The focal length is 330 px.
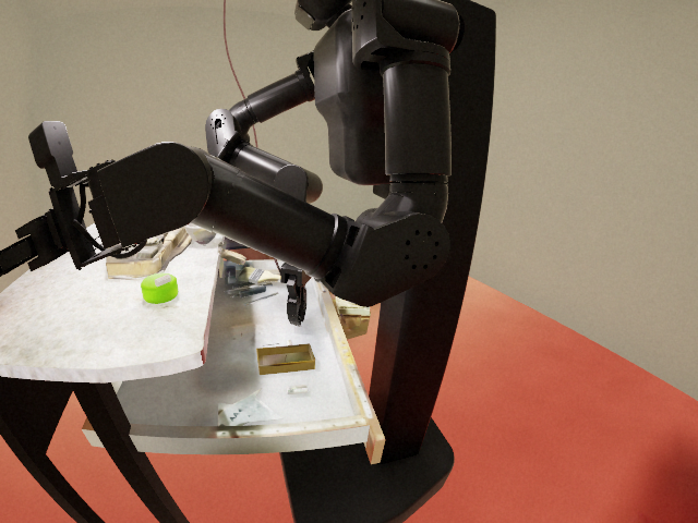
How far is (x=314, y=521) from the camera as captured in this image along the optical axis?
2.330 ft

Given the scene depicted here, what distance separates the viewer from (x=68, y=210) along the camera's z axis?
26.9 centimetres

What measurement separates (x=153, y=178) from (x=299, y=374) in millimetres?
521

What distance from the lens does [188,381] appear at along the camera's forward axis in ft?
1.911

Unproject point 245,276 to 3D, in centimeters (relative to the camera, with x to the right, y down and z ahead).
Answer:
(-33.7, 4.8, 102.9)

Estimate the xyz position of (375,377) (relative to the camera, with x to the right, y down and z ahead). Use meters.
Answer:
(0.077, 0.336, 0.900)

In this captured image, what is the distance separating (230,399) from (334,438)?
0.217 meters

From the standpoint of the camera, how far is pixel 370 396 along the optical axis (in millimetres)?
951

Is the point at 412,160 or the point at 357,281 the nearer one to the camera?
the point at 357,281

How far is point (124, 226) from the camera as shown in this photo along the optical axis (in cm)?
24.1

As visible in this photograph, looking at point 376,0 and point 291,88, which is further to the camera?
point 291,88

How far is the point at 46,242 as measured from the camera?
0.831 feet

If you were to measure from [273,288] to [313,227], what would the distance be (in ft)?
2.404

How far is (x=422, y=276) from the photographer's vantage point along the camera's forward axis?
1.142 feet

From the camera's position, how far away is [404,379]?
2.588 feet

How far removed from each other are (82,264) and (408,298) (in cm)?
60.7

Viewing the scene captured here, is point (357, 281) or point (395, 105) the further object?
point (395, 105)

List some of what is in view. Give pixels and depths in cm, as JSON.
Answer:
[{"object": "pale lettered wrapper", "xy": [248, 413], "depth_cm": 52.8}]
